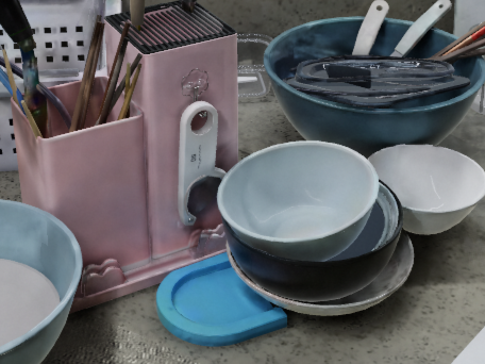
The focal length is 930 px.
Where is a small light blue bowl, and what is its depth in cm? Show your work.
Position in the image: (329, 192)
Edge pixels: (219, 185), (371, 211)
Size in the image = √((371 − 219)² + (211 − 185)²) = 154 px
Real size ≈ 14.8 cm
Distance = focal length × real size ÷ size in the image = 930 × 14.8 ÷ 154 = 89.4 cm
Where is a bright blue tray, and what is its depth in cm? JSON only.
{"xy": [193, 309], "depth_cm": 85.0}
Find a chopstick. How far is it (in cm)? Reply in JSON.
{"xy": [107, 101], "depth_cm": 82.6}
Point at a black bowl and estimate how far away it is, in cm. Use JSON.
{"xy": [279, 269], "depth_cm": 80.6}
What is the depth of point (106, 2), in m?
1.195
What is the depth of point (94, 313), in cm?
84.8
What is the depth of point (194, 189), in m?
0.885
